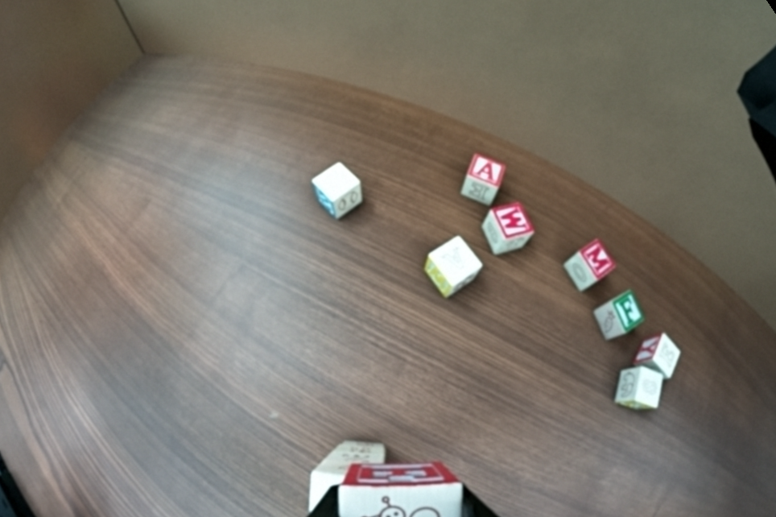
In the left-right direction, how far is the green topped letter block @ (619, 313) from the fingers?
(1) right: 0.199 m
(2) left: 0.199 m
(1) right: 0.199 m
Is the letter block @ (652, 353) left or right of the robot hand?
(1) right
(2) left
(1) right
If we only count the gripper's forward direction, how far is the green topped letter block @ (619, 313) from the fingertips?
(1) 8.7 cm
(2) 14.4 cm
(2) 14.4 cm
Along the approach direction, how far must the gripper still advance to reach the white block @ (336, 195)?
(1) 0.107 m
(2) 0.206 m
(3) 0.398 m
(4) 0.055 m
(2) 0.206 m
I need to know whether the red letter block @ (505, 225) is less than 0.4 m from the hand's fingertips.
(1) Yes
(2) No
(1) Yes
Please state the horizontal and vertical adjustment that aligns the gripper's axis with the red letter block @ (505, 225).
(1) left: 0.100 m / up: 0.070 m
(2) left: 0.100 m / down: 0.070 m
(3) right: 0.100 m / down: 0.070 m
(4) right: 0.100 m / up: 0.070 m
(4) right: 0.100 m / up: 0.070 m
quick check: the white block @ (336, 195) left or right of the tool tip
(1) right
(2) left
(2) left
